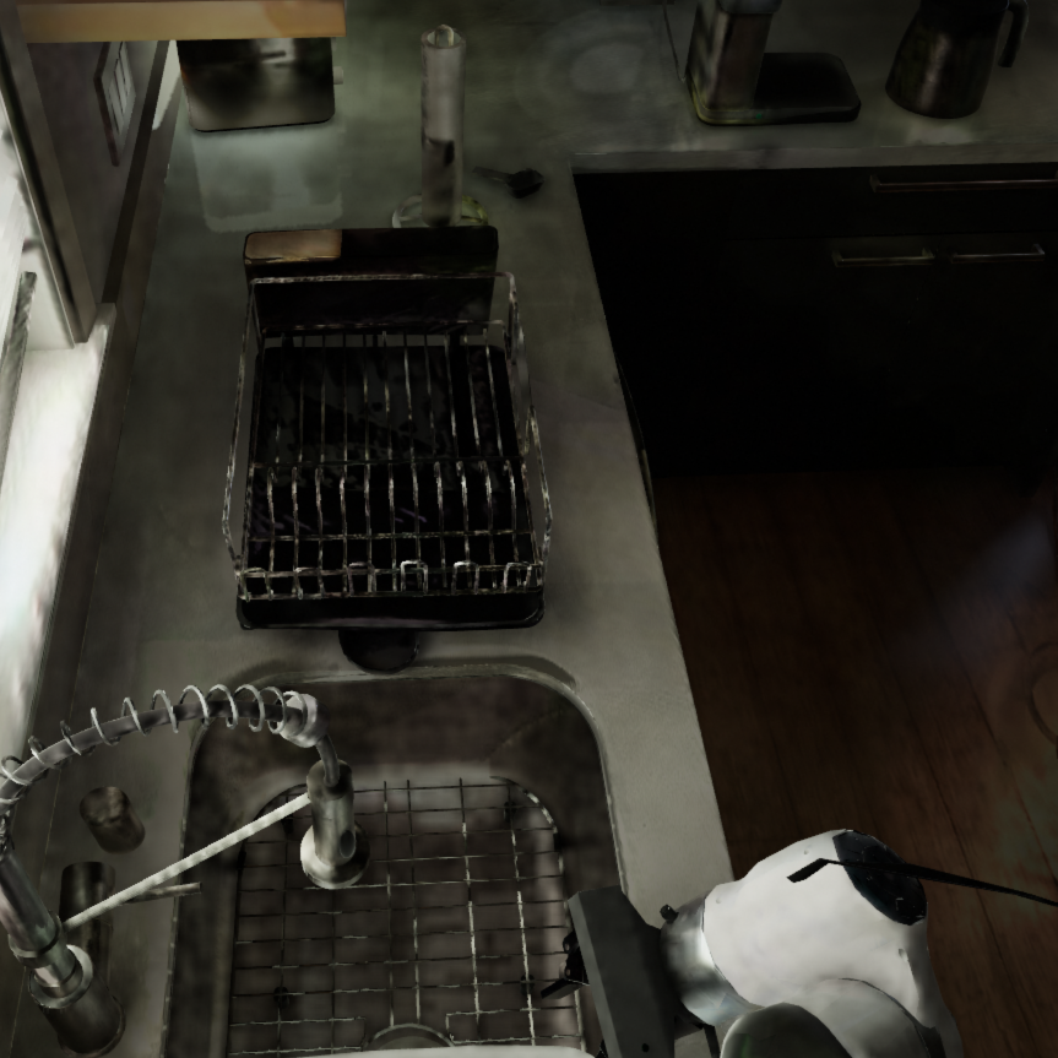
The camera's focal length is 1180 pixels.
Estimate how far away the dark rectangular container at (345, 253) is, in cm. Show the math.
Actual size ≈ 30.6 cm
Edges: (243, 262), (498, 241)
Apparent size = √((498 - 243)² + (262 - 241)²) = 256 px
Distance = focal length × actual size / apparent size = 1180 × 30.6 / 256 = 141.0 cm
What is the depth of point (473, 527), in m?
1.276
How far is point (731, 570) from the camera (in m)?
2.434
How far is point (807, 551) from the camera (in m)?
2.470
